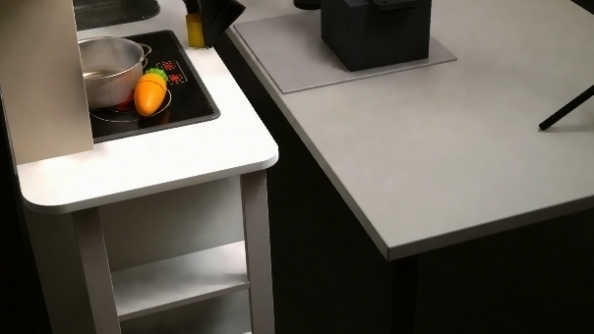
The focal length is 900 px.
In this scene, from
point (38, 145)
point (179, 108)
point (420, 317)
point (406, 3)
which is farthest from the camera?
point (420, 317)

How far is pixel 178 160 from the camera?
1040 millimetres

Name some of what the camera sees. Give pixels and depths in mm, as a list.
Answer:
- toy carrot (149, 90): 1104 mm
- yellow block (192, 19): 1274 mm

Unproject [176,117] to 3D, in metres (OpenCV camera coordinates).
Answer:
(-0.150, -0.062, 1.116)

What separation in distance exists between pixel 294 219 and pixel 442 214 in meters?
0.742

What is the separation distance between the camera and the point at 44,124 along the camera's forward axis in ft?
3.363

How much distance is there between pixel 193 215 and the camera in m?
1.165

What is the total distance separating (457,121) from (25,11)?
2.177 ft

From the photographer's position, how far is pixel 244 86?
234.8 centimetres

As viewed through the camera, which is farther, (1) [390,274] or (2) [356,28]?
(2) [356,28]

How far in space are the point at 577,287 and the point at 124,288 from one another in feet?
2.983

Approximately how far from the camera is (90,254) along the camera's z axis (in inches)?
40.83

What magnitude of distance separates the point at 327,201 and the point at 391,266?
0.746 m

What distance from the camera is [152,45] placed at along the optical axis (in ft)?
4.228

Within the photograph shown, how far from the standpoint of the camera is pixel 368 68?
1.468 metres

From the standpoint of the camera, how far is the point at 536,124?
1325mm

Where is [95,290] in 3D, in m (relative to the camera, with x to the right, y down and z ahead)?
(-0.238, 0.146, 1.066)

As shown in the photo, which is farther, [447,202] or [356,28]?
[356,28]
